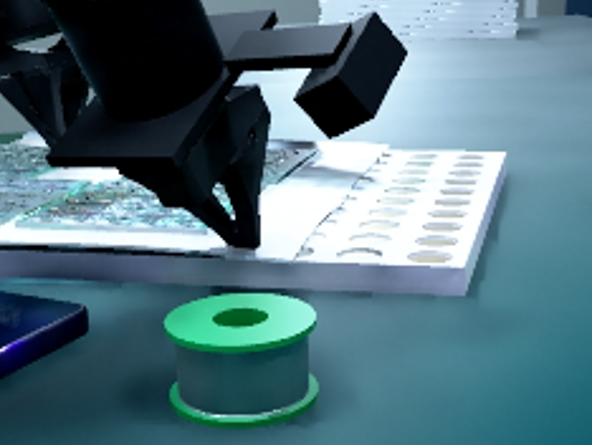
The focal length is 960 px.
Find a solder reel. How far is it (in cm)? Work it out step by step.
Pixel: (216, 357)
Endpoints: (177, 362), (308, 358)
Span in the image = √((308 − 177)² + (362 − 358)²) = 131 px
Physical span ≈ 4.6 cm
Depth = focal length × physical span ÷ span in the image = 960 × 4.6 ÷ 131 = 33.7 cm
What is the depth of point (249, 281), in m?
0.471
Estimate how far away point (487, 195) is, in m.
0.575
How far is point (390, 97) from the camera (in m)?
1.161
